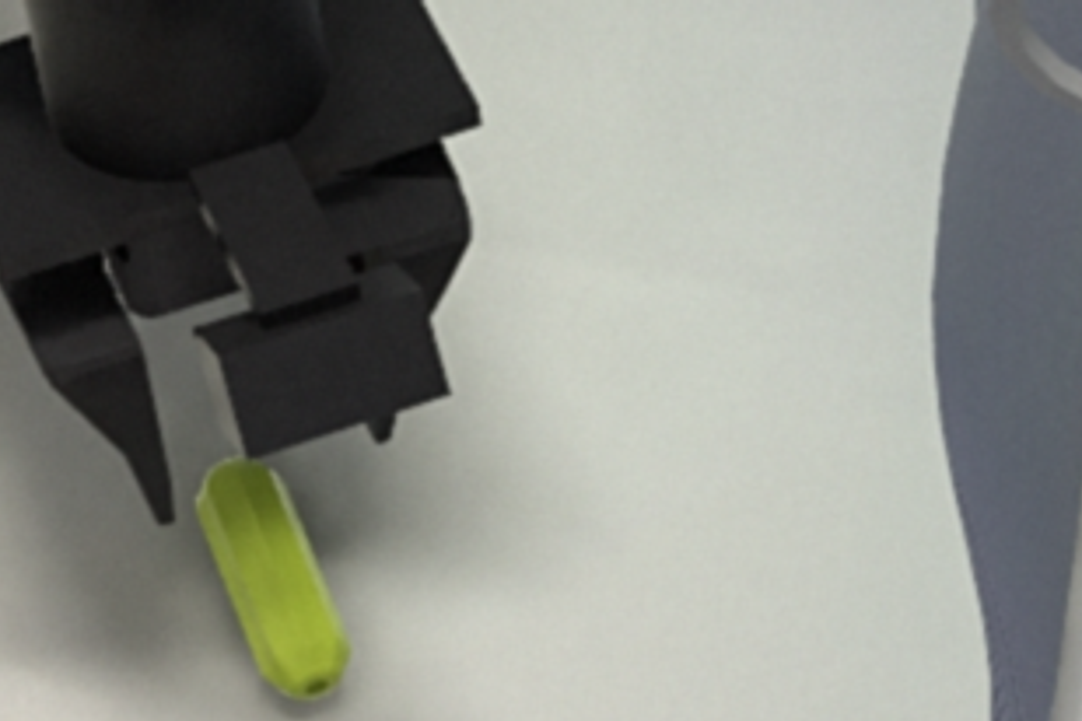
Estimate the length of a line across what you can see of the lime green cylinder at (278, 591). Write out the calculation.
True size ≈ 5.5 cm
Edge pixels: (225, 458), (320, 695)
Size in pixels = √((320 - 225)² + (695 - 458)²) = 255 px
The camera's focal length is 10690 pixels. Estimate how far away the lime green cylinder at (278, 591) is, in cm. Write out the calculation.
Depth = focal length × true size / size in pixels = 10690 × 5.5 / 255 = 230.6 cm
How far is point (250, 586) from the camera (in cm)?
222.5
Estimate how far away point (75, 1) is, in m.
2.090
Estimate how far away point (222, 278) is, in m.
2.131
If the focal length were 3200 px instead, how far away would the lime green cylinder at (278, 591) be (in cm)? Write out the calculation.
Depth = focal length × true size / size in pixels = 3200 × 5.5 / 255 = 69.0 cm
